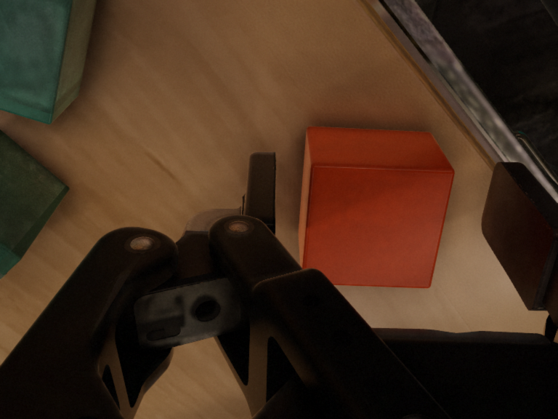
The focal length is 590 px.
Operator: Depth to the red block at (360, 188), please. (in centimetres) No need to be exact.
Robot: I'd estimate 15 centimetres.
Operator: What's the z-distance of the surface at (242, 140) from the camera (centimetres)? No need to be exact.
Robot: It's about 17 centimetres away.
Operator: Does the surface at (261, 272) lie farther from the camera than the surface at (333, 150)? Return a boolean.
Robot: False
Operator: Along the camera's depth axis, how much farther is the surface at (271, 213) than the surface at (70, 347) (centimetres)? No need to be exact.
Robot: 4 centimetres.
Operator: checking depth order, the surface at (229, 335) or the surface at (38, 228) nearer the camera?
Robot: The surface at (229, 335) is closer to the camera.
